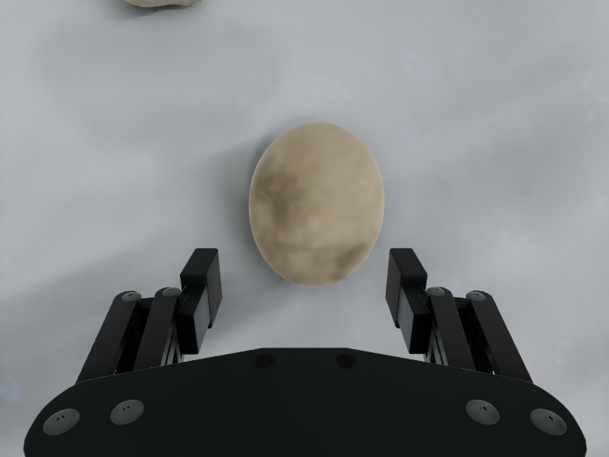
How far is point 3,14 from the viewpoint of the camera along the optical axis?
178mm

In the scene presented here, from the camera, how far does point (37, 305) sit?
0.174 metres

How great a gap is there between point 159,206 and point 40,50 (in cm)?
8.5

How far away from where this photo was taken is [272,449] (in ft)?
0.207

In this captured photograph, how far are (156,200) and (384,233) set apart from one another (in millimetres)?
107

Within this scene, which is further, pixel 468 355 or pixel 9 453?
pixel 9 453

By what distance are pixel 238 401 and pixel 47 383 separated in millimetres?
145

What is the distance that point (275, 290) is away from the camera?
191mm

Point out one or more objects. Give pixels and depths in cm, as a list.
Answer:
- beige round fruit (338, 217): 14.0 cm

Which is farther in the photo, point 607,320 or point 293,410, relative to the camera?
point 607,320

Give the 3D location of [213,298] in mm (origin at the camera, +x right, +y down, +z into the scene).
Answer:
(-28, 22, 128)

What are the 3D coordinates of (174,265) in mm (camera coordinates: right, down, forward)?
(-58, 16, 184)

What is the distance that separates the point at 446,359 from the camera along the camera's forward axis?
3.40 inches

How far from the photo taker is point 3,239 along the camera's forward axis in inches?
6.83

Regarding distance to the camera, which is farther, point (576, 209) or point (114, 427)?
point (576, 209)

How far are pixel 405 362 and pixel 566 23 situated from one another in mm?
233

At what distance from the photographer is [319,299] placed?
19.4 cm

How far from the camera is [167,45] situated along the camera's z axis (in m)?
0.189
